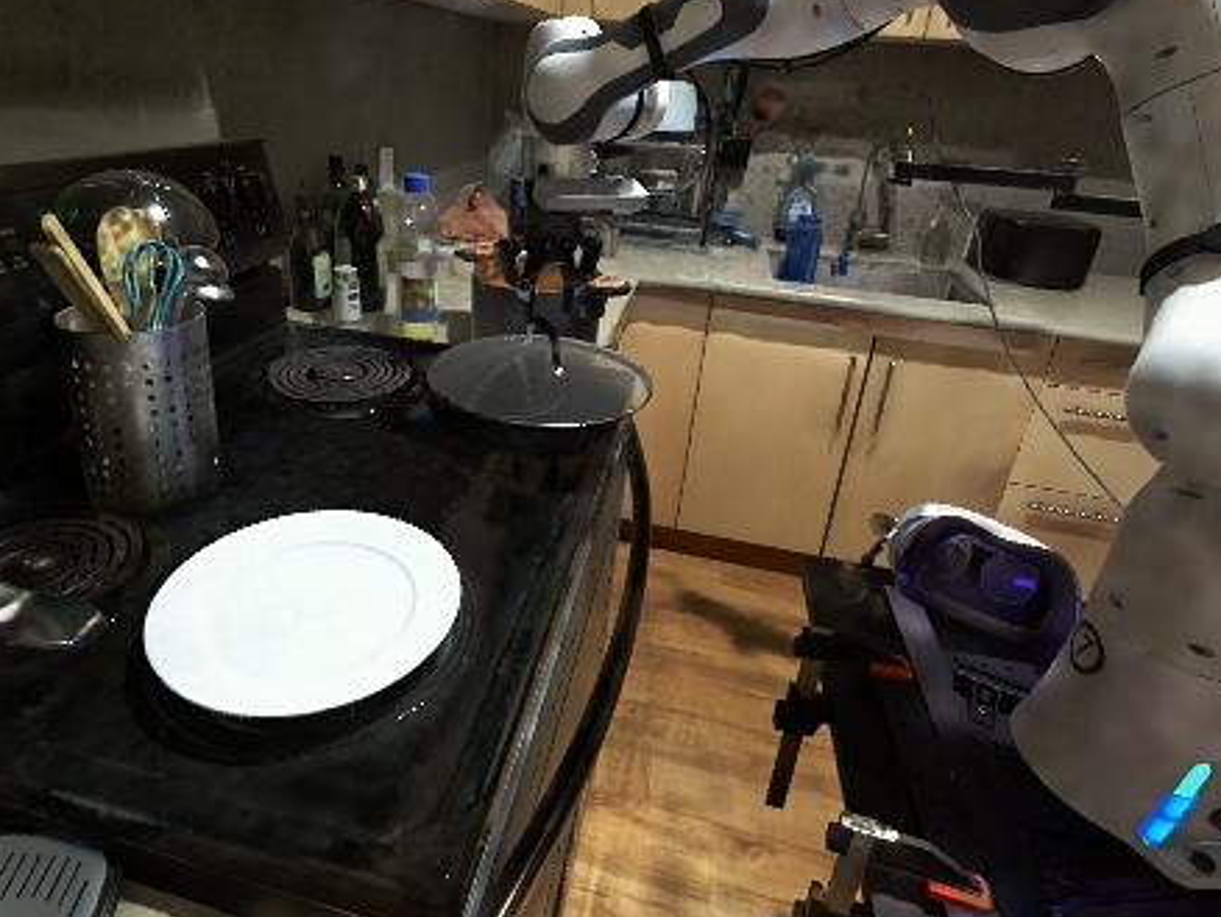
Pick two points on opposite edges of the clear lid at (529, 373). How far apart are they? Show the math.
Physical span ≈ 30.4 cm
Opposite edges: (426, 373), (646, 373)
Span in the image = 646 − 426 = 220 px
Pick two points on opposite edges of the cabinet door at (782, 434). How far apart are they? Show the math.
Physical span ≈ 39.3 cm
Opposite edges: (694, 420), (847, 445)
Span in the image = √((847 − 694)² + (445 − 420)²) = 155 px
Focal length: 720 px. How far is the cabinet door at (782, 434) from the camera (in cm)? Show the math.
Depth = focal length × physical span / span in the image = 720 × 39.3 / 155 = 182.6 cm
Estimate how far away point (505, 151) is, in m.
2.391
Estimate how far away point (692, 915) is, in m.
1.229
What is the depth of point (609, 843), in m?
1.336
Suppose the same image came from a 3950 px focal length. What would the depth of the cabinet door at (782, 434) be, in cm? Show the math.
Depth = focal length × physical span / span in the image = 3950 × 39.3 / 155 = 1001.5 cm
